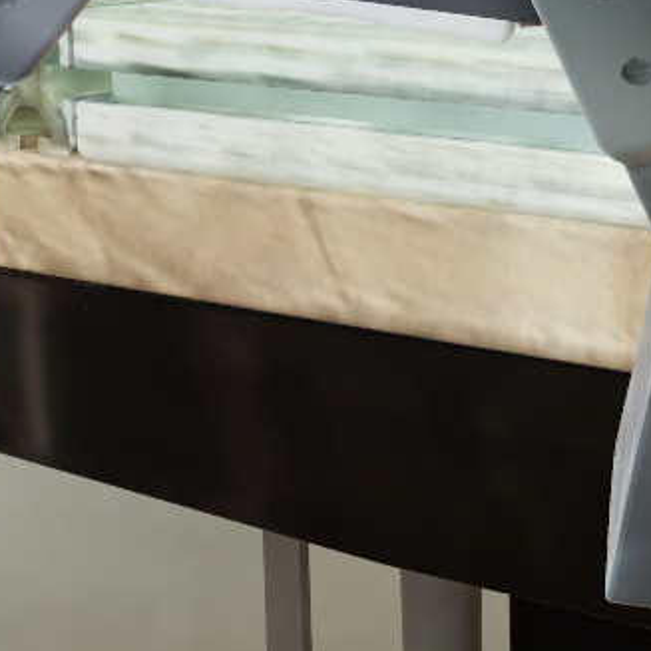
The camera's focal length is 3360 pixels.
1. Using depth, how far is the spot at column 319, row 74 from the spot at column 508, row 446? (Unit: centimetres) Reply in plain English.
As the crow flies, the spot at column 319, row 74 to the spot at column 508, row 446 is 10.0 cm.
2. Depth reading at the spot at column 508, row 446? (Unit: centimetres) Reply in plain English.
As far as I can tell, the spot at column 508, row 446 is 76.3 cm from the camera.
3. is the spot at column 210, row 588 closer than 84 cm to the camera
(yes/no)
No.
